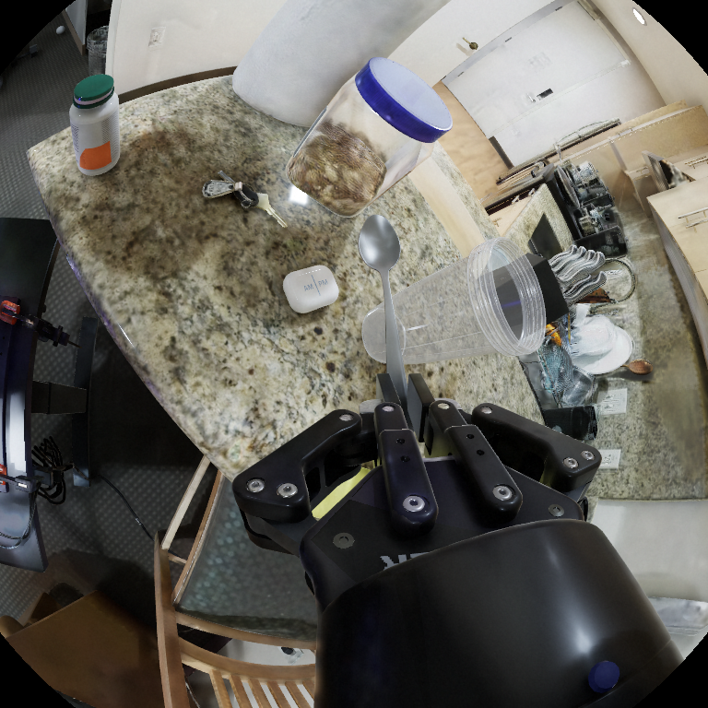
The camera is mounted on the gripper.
<question>For my depth test, please say which of the clear tall plastic cup at (x=475, y=297) and the wooden chair at (x=259, y=608) is the farther object.</question>
<answer>wooden chair</answer>
<question>Say how far the clear tall plastic cup at (x=475, y=297) is from the metal spoon at (x=379, y=245). Give it in inches. A rough figure will do.</question>
<answer>3</answer>
<question>How far back is the spot at (x=619, y=392) relative to the metal spoon at (x=379, y=245), as seen by the camera (inches)? A rough figure will do.</question>
<answer>22</answer>
<question>How far back from the lens is the clear jar at (x=347, y=169) (inches)? A rough figure will do.</question>
<answer>12</answer>
